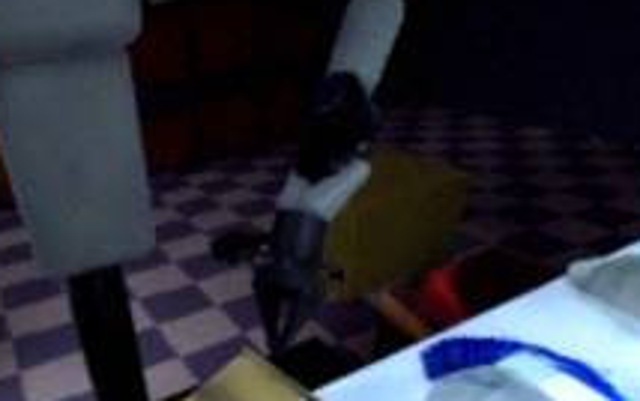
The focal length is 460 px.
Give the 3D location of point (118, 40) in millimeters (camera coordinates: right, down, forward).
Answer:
(-228, -170, 493)

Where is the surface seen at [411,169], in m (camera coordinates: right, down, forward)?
(0.362, -0.107, 2.382)

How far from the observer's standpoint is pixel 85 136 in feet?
1.69

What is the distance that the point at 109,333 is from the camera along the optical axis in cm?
73.9

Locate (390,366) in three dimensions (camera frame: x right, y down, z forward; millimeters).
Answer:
(101, 284, 781)

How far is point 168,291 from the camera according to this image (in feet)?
6.81

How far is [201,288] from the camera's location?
83.49 inches

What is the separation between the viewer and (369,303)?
83.31 inches

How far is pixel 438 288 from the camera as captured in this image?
1521 mm

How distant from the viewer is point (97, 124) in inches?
20.48

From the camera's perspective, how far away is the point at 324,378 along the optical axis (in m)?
1.66

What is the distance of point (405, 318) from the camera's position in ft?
4.20
